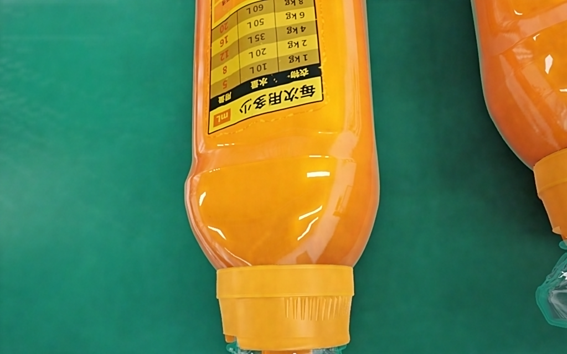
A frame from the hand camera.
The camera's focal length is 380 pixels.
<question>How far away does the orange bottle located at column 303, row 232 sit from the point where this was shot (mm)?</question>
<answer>129 mm</answer>
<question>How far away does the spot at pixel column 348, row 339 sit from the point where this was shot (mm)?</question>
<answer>144 mm</answer>
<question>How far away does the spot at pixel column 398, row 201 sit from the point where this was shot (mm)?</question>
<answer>186 mm</answer>
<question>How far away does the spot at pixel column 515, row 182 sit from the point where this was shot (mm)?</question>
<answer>172 mm</answer>
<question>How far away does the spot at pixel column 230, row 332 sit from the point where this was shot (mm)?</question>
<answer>139 mm</answer>
